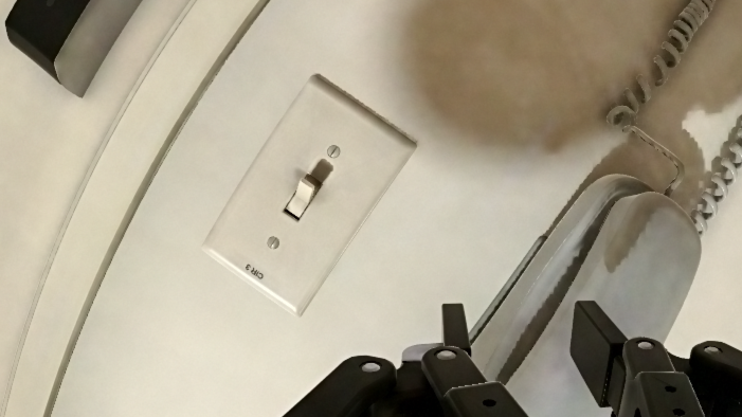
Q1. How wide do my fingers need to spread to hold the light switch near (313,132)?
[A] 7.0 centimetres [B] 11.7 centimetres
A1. A

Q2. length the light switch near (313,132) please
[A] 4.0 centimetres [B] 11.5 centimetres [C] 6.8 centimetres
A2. B

